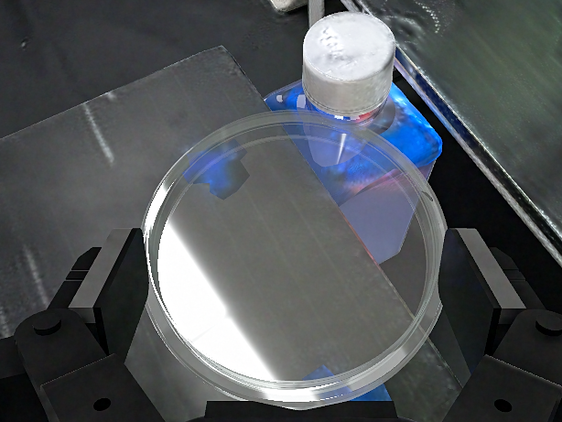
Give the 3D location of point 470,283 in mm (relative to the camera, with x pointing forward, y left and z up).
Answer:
(126, -44, -17)

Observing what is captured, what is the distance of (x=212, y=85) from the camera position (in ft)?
0.878

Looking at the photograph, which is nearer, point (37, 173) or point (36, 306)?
point (36, 306)

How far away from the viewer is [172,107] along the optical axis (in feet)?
0.862

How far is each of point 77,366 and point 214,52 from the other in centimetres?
21.2

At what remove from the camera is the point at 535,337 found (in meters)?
0.101

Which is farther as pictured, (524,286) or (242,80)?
(242,80)

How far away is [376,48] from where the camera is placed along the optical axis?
22.7 cm

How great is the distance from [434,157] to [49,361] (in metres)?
0.214

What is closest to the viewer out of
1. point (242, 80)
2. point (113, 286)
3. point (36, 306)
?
point (113, 286)

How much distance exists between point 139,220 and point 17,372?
13.8cm

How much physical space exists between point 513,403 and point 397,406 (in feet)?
0.405

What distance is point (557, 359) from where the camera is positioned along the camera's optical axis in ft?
0.316

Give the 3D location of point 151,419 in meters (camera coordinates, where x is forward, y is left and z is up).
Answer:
(0.078, 0.019, -0.030)

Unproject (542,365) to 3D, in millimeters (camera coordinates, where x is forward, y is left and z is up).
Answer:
(95, -46, -27)

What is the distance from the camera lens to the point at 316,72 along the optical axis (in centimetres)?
22.5

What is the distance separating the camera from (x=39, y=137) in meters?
0.258

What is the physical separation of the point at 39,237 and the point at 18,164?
0.041 m

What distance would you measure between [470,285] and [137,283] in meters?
0.082

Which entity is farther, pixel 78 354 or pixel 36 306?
pixel 36 306

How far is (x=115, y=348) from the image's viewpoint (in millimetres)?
122

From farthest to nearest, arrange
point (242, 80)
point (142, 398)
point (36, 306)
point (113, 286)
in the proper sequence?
1. point (242, 80)
2. point (36, 306)
3. point (113, 286)
4. point (142, 398)

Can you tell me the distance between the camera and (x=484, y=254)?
0.130m
